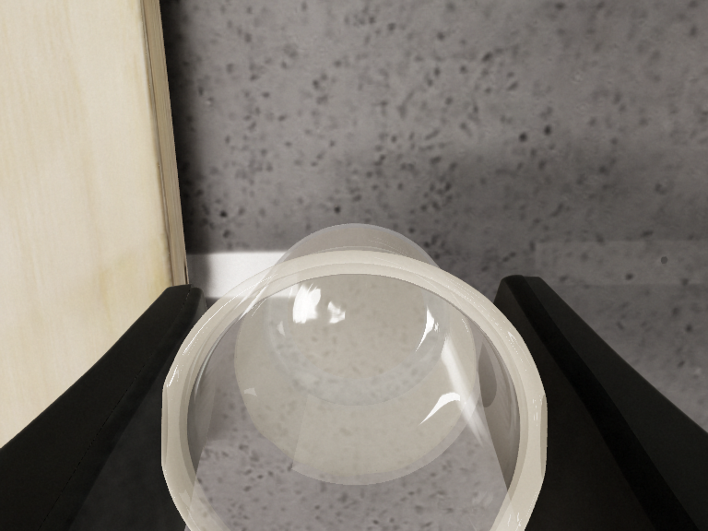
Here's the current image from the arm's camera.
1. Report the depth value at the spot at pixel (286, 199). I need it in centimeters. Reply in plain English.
The distance from the camera to the spot at pixel (286, 199) is 16 cm.
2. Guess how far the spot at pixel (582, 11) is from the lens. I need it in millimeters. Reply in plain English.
In camera coordinates, the spot at pixel (582, 11) has a depth of 149 mm.
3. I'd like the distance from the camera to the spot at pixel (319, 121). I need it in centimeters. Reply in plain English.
The depth of the spot at pixel (319, 121) is 16 cm.
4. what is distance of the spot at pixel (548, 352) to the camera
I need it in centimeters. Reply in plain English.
Relative to the camera, the spot at pixel (548, 352) sits at a depth of 6 cm.
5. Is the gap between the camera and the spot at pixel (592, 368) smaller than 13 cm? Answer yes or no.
yes
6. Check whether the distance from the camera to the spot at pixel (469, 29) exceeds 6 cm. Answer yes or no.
yes
